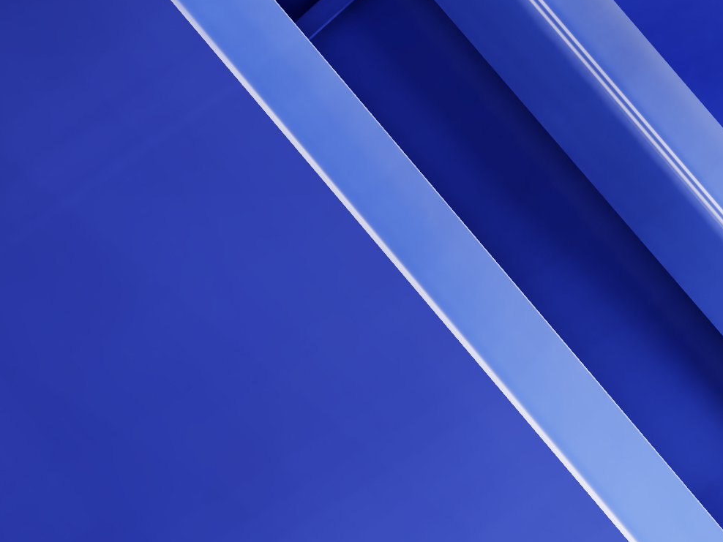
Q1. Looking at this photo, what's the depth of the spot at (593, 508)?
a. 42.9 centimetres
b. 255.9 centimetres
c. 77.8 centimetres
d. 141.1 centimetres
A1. a

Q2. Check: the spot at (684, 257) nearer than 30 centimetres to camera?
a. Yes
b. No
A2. b

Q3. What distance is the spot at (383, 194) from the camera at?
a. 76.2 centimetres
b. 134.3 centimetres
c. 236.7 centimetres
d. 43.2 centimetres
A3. d

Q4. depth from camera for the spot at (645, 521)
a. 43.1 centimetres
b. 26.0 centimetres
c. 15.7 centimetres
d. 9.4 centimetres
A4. a

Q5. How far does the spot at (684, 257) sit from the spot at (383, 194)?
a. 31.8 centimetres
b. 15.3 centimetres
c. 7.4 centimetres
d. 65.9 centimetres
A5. c

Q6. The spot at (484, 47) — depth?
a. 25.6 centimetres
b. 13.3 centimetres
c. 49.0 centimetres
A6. c

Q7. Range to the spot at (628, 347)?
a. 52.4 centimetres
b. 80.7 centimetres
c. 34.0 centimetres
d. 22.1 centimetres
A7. a

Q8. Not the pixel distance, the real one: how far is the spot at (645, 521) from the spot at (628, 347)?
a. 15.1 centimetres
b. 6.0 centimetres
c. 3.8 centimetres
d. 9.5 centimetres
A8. d

